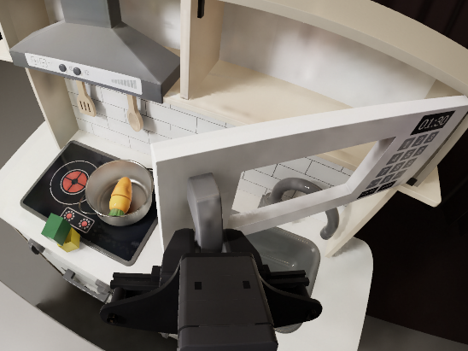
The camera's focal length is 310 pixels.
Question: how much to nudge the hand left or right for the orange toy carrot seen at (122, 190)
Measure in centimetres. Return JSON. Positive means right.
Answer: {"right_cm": -12.8}

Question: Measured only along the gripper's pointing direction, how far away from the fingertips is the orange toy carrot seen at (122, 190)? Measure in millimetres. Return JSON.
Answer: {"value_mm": 329}

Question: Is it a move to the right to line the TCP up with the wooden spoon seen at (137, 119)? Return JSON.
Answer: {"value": false}

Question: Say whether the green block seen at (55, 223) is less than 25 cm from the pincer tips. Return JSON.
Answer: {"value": false}

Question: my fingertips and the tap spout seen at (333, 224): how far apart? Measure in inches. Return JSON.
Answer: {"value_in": 12.6}

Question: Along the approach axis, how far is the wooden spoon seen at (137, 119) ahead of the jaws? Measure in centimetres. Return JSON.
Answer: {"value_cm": 36.2}

